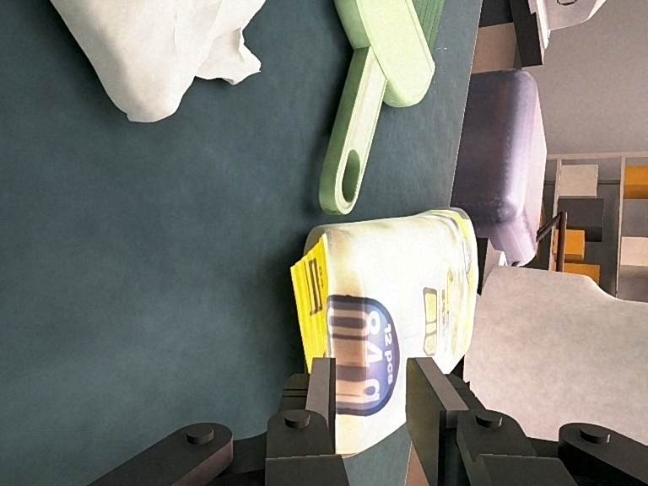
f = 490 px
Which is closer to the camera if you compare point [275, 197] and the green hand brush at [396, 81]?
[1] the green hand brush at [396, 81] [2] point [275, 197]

[2]

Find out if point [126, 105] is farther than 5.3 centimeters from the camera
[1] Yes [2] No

[1]

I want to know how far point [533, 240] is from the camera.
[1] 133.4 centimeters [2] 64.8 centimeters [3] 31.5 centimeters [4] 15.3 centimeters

[2]

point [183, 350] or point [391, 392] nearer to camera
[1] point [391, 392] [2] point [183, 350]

[2]

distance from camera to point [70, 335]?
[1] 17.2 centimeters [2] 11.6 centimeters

[2]

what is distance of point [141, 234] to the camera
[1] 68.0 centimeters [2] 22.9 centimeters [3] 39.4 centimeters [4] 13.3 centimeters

[4]

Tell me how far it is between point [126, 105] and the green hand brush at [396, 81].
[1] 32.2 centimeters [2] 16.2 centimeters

[2]

